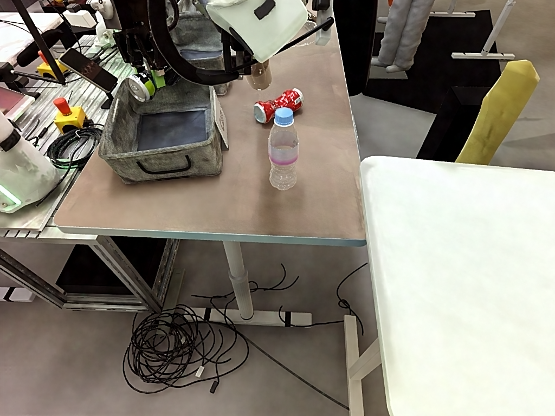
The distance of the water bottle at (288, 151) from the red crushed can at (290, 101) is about 11.0 inches.
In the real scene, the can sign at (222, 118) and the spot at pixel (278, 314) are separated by 34.6 inches, point to point.
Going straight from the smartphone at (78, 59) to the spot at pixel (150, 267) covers 30.1 inches.
